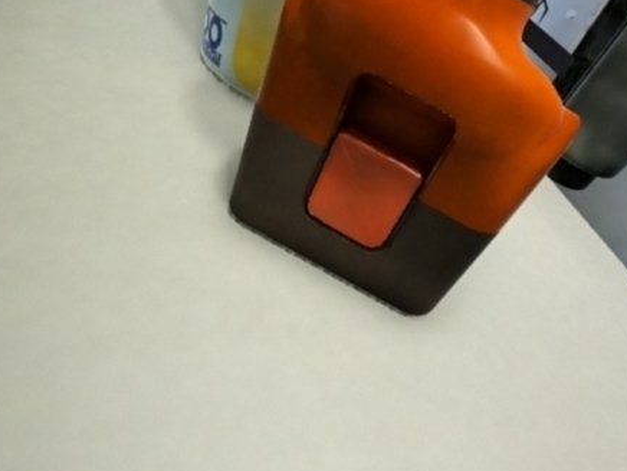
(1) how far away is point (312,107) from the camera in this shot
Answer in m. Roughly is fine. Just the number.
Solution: 0.09
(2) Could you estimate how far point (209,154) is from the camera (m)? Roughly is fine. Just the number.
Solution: 0.14
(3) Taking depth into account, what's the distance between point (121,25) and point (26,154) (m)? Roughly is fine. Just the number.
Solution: 0.11
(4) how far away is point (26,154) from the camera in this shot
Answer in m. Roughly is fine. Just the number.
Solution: 0.11
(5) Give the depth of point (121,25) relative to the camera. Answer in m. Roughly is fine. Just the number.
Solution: 0.19
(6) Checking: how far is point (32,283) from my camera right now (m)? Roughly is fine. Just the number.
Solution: 0.09
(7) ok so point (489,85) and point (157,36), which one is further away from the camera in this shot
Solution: point (157,36)
